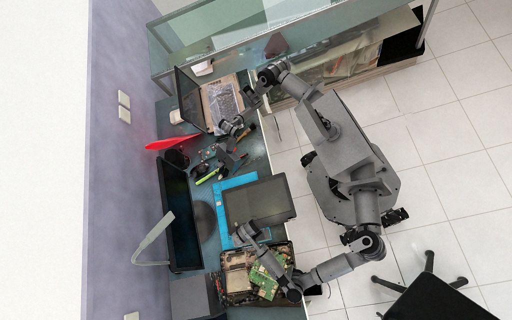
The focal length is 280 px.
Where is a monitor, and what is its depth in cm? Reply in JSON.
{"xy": [200, 227], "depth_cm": 148.4}
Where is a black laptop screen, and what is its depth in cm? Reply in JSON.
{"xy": [259, 199], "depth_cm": 145.0}
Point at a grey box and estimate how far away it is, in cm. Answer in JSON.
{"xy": [204, 286], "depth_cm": 124.9}
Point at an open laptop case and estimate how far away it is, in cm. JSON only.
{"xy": [242, 289], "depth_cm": 131.9}
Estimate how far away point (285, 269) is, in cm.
130.0
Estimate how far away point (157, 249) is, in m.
1.447
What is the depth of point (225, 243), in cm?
143.6
